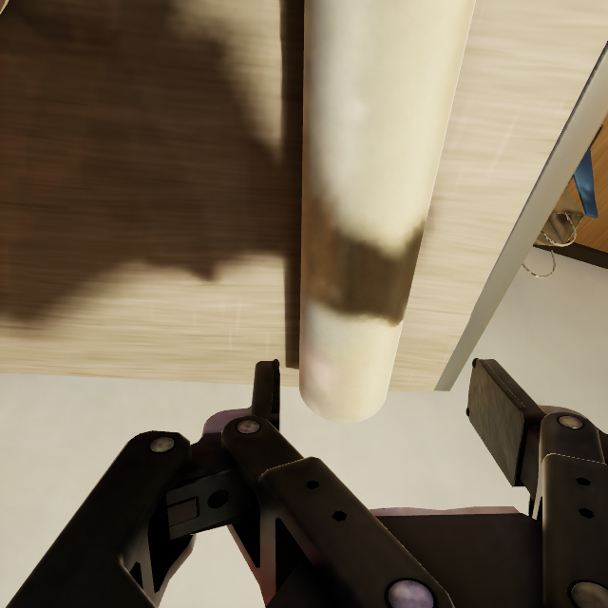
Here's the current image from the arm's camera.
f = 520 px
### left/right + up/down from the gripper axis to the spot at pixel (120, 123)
Just 8.7cm to the left and 8.0cm up.

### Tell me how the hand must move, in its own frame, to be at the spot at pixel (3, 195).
You'd move 13.9cm to the left, 5.4cm up and 6.0cm forward.

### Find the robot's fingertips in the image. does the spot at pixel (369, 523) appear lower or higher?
In the image, the spot at pixel (369, 523) appears lower than the robot's fingertips.

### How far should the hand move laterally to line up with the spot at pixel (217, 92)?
5.1cm to the left, roughly.

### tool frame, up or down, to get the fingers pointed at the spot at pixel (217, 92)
The gripper should go up.

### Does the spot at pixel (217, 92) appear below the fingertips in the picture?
No.

